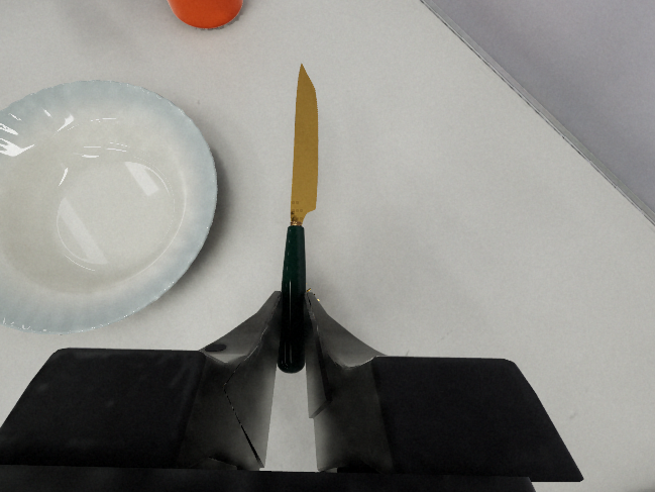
| the white plate at column 84, row 184 distance from lens | 8.4 inches |
| measured depth of point column 468, row 401 | 1.3 inches |
| point column 271, row 223 camera range | 9.2 inches |
| the knife at column 305, row 137 ↔ the white plate at column 84, row 184 distance | 8.7 inches |
| direct distance point column 157, row 150–point column 421, row 17 | 13.3 inches |
